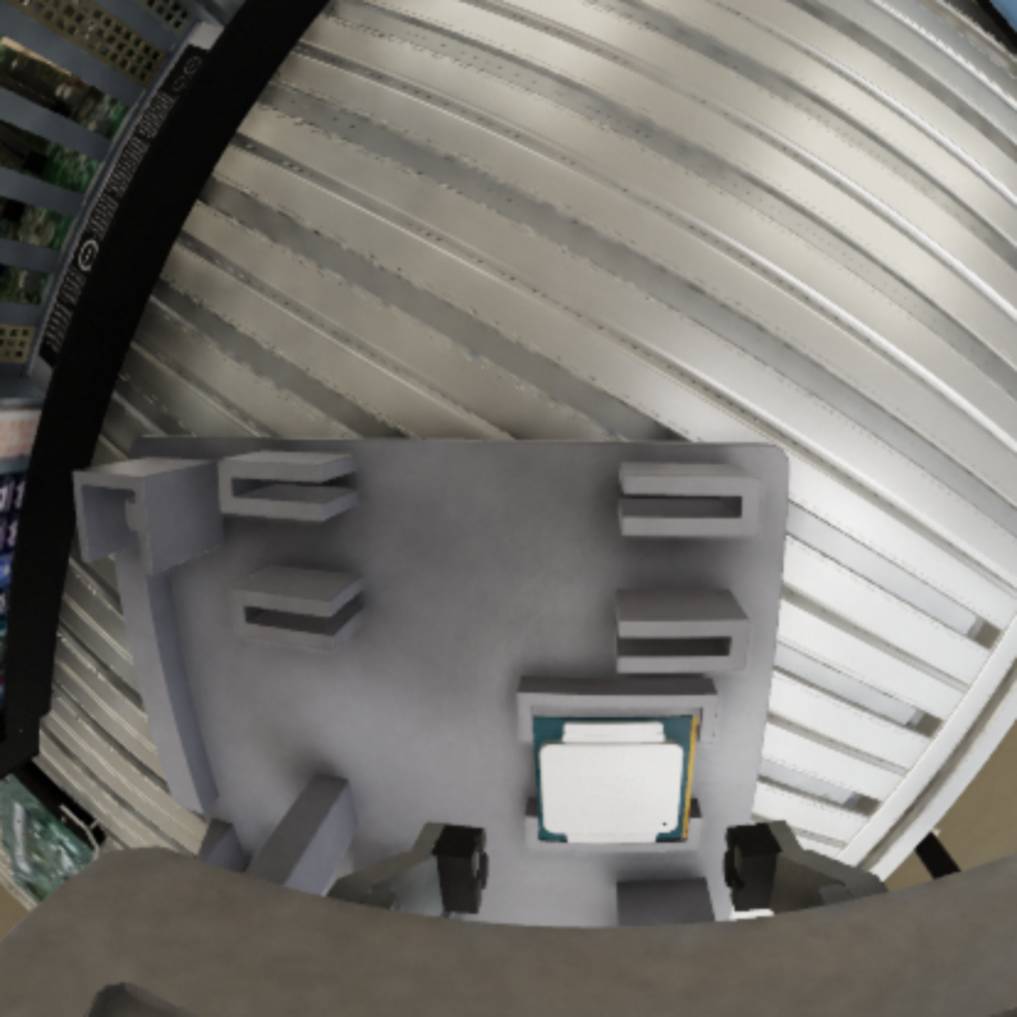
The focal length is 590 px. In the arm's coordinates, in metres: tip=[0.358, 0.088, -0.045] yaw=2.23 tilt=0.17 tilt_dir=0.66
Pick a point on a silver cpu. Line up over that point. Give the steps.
Silver cpu: at (595, 797)
Going straight down, the gripper lands at: (604, 771)
Offset right in the image ≈ -0.002 m
Offset up in the image ≈ -0.011 m
Image right, in the arm's axes = (cos(yaw), sin(yaw)) = (cos(2.23), sin(2.23)) = (-0.612, 0.790)
Image up, in the arm's axes = (-sin(yaw), cos(yaw)) = (-0.790, -0.612)
Move = offset right * image right + offset up * image up = -0.002 * (-0.612, 0.790) + (-0.011) * (-0.790, -0.612) = (0.010, 0.005) m
Goal = tip + move = (0.358, 0.088) + (0.010, 0.005) = (0.368, 0.093) m
Distance to move = sqrt(0.010^2 + 0.005^2) = 0.011 m
Lined up before moving (within 0.02 m)? 0.011 < 0.02, so yes
